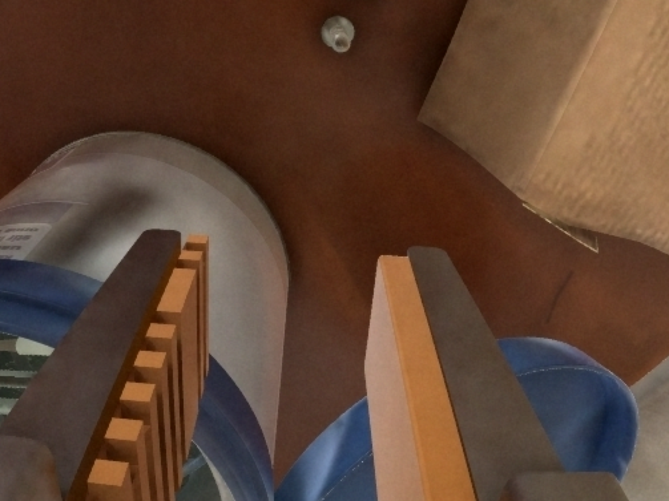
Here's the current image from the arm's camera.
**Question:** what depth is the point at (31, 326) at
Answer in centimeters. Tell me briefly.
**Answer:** The point at (31, 326) sits 13.0 cm from the camera.

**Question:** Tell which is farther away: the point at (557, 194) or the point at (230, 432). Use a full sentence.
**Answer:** For the point at (557, 194) versus the point at (230, 432), the deeper object is the point at (557, 194).

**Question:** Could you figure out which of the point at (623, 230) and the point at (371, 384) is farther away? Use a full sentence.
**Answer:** Between the point at (623, 230) and the point at (371, 384), the greater distance from the camera belongs to the point at (623, 230).

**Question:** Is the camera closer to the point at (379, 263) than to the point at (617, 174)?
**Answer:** yes

